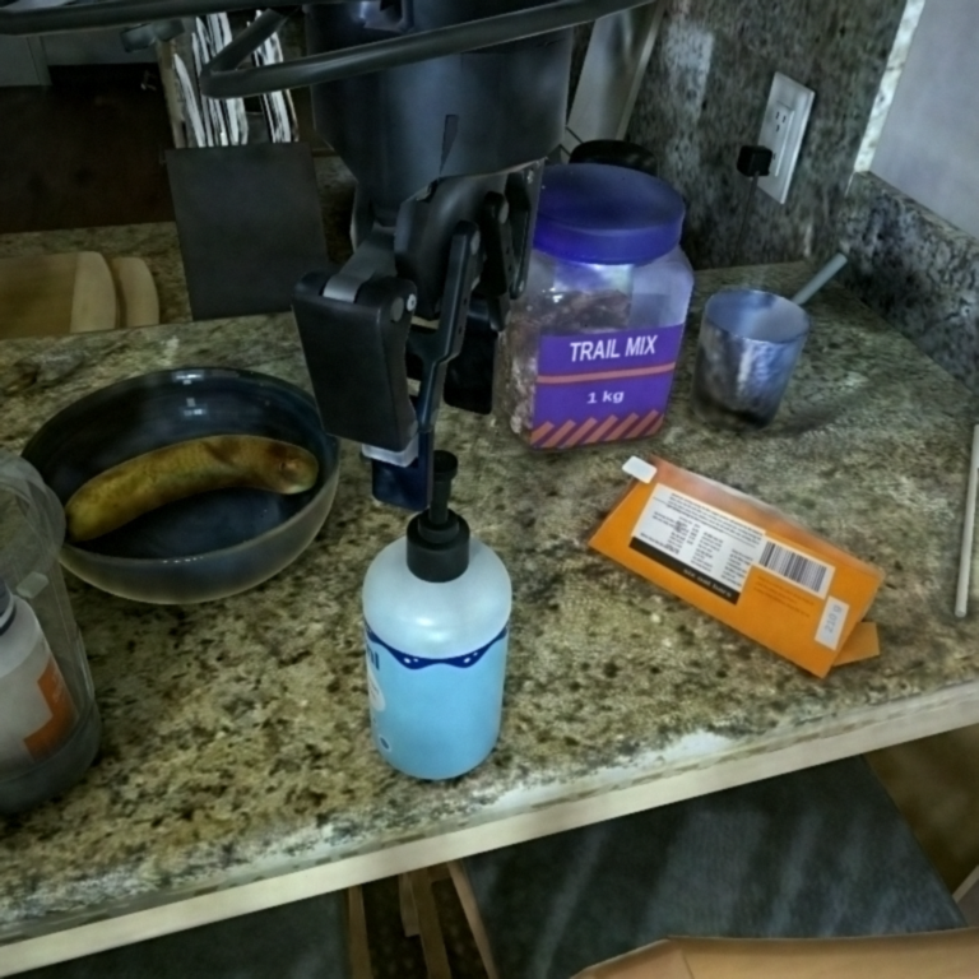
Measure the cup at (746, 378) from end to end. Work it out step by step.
Actual size ~ 11.0 cm
Edges: (738, 432), (761, 290)
Size in pixels = sqrt((761 - 738)**2 + (432 - 290)**2) = 144 px
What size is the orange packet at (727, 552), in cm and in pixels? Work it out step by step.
Actual size ~ 17.3 cm
Edges: (623, 493), (878, 638)
Size in pixels = sqrt((878 - 623)**2 + (638 - 493)**2) = 293 px
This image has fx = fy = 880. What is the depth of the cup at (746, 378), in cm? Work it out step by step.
Distance from the camera = focal length * actual size / size in pixels = 880 * 11.0 / 144 = 67.2 cm
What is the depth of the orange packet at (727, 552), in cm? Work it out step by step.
Distance from the camera = focal length * actual size / size in pixels = 880 * 17.3 / 293 = 52.0 cm
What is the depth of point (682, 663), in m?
0.505
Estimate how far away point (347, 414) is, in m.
0.264
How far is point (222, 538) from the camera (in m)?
0.549
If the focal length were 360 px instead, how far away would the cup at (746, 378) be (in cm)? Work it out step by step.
Distance from the camera = focal length * actual size / size in pixels = 360 * 11.0 / 144 = 27.5 cm
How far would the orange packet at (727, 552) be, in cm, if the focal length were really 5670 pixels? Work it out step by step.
Distance from the camera = focal length * actual size / size in pixels = 5670 * 17.3 / 293 = 334.8 cm
